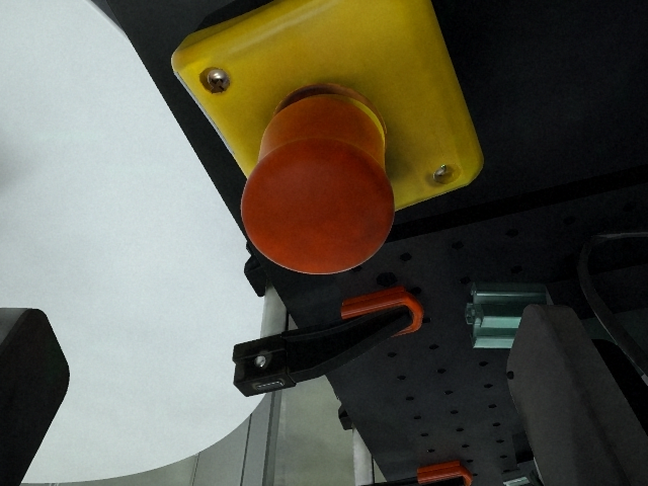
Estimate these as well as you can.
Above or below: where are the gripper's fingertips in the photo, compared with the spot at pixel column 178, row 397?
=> Above.
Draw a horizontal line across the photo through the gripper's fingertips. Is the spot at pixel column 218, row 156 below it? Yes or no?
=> No.
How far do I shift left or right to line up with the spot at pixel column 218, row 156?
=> Left by 4 cm.
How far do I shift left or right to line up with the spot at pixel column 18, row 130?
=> Left by 23 cm.
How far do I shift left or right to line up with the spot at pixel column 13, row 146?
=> Left by 24 cm.
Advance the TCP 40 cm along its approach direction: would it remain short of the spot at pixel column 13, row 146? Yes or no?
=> No.
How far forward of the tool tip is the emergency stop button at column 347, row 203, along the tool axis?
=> Approximately 2 cm.
